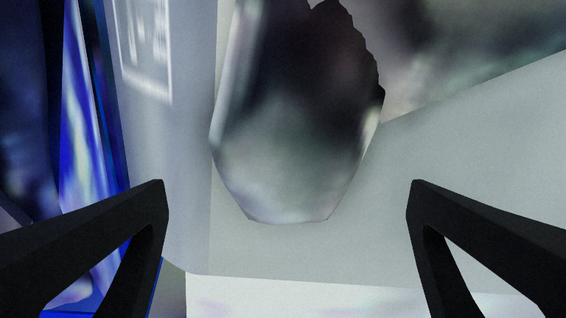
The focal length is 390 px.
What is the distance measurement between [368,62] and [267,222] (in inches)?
2.62

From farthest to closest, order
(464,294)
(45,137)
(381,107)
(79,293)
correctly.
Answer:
(79,293)
(45,137)
(381,107)
(464,294)

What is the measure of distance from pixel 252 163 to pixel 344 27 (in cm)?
4.7

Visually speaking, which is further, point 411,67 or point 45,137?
point 45,137

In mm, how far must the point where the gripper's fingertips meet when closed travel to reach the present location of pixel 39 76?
108

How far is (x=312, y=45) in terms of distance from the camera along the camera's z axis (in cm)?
10.3

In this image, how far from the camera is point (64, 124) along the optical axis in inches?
6.63

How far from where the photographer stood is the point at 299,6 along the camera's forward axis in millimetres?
99

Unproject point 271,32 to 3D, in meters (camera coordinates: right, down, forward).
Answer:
(-0.003, -0.033, 0.102)

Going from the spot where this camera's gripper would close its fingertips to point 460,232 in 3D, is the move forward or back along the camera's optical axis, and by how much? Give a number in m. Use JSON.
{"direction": "back", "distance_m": 0.034}

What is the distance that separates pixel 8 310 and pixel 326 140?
0.085m

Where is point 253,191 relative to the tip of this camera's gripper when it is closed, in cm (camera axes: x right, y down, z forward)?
(-1.1, -0.1, 0.6)

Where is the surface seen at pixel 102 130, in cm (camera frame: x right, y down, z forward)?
(-9.1, -1.4, 19.7)

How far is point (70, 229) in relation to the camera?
0.071 meters

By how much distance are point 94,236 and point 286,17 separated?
68 mm

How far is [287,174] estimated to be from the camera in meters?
0.120

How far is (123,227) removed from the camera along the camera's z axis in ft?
0.294

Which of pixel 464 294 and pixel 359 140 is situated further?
pixel 359 140

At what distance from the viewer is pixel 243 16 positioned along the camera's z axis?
10.5 cm

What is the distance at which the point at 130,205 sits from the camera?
93 mm

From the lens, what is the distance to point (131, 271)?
10.2 centimetres

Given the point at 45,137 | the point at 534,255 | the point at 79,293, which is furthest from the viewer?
the point at 79,293

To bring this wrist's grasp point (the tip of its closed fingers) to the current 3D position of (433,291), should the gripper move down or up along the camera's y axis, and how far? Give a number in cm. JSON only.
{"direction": "down", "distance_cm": 2.3}

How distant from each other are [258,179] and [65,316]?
0.301 metres

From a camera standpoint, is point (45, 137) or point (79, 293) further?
point (79, 293)

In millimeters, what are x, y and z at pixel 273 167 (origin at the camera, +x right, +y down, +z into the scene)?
(-3, 3, 117)

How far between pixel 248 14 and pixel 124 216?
2.35 inches
